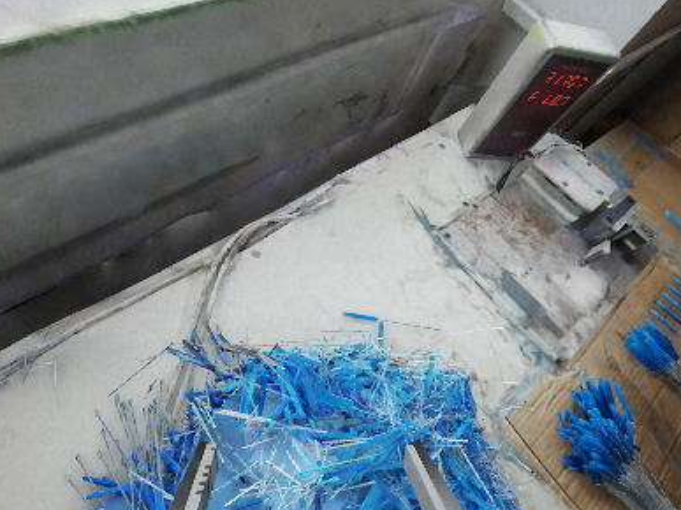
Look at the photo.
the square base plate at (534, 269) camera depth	22 in
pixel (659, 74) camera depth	35 in
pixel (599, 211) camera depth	27 in
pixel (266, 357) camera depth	9 in
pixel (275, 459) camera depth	9 in
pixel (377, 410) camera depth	10 in
